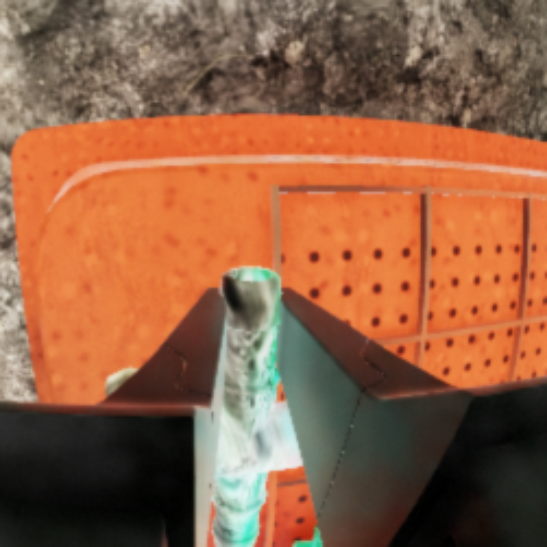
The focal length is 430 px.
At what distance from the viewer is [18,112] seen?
339 millimetres

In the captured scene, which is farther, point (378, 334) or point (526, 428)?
point (378, 334)

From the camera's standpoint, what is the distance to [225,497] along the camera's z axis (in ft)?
0.385

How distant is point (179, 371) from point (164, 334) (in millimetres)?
117

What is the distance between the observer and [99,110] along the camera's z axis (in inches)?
14.46

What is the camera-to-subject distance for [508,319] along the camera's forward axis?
0.229m

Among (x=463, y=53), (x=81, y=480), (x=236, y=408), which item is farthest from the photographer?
(x=463, y=53)

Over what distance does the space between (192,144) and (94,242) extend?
14.5 cm

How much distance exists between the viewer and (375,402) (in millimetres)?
59

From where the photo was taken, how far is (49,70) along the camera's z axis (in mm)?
326

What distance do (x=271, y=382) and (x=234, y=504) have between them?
0.044 m

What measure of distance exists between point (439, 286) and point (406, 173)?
0.058 metres

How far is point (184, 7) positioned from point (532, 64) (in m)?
0.427

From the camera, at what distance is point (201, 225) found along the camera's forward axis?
0.573 feet

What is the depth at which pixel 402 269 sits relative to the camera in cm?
20.3

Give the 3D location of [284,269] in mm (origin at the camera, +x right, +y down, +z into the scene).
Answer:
(5, -2, 187)

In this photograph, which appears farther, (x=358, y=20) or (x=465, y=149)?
(x=358, y=20)

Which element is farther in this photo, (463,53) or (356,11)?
(463,53)

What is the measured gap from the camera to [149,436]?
35mm

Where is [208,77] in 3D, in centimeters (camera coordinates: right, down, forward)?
(-5.5, -18.6, 37.7)

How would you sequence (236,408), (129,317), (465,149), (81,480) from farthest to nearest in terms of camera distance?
1. (465,149)
2. (129,317)
3. (236,408)
4. (81,480)

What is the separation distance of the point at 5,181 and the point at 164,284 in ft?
0.960

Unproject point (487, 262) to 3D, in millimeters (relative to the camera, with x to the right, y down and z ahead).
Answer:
(117, -7, 218)
